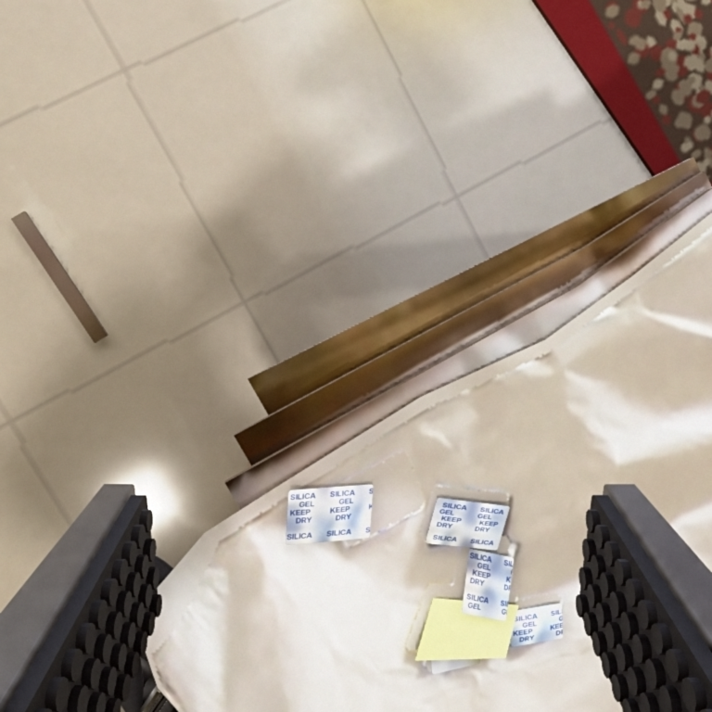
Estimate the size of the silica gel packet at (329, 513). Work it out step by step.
Physical size ≈ 4.4 cm
Edges: (287, 517), (371, 511)
Apparent size = √((371 − 287)² + (517 − 511)²) = 84 px
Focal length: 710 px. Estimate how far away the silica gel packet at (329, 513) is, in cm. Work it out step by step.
Depth = focal length × physical size / apparent size = 710 × 4.4 / 84 = 37.2 cm
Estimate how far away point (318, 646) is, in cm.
37.0
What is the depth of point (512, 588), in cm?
39.0
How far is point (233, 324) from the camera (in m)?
0.867
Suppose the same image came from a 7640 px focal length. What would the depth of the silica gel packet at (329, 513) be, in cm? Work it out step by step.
Depth = focal length × physical size / apparent size = 7640 × 4.4 / 84 = 400.2 cm
